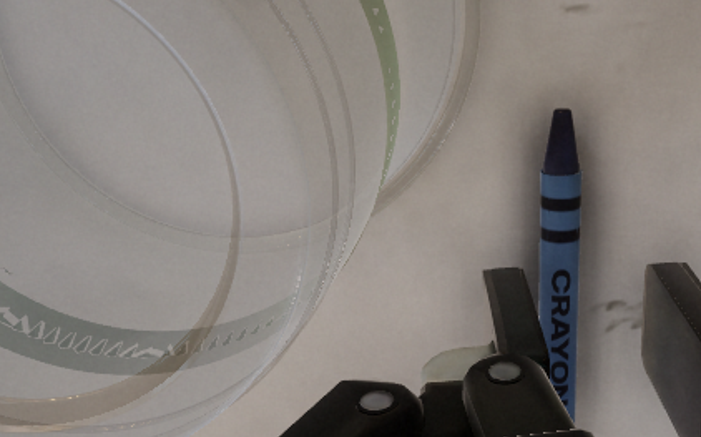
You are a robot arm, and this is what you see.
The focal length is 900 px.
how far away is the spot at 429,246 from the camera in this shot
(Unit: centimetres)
Approximately 19.0 centimetres.
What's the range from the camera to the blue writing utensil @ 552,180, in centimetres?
Depth: 17.6 centimetres.
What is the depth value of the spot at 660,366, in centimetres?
15.8 centimetres from the camera.
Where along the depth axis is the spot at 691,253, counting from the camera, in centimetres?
It's about 18.8 centimetres away.
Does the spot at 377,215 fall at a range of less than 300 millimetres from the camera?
Yes
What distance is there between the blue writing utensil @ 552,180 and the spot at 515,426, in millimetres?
Looks like 75 millimetres.
